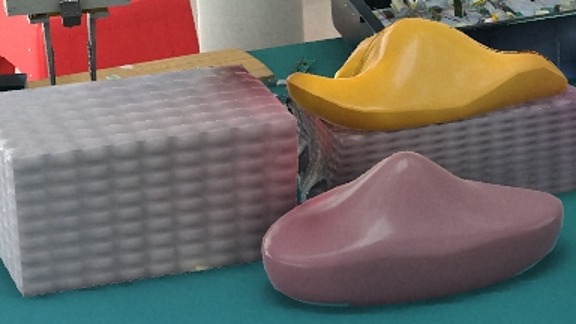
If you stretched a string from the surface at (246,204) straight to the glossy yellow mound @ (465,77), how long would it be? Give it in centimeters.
33 cm.
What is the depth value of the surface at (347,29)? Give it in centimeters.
501 cm.
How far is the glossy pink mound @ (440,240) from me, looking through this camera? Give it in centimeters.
424 cm.
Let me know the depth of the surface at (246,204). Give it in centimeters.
435 cm.
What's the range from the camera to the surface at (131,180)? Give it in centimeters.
430 cm.
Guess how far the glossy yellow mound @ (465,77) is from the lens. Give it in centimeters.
446 cm.
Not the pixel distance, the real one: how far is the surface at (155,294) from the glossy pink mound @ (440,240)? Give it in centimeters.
36 cm.
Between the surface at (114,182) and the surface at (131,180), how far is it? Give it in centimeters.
2 cm.
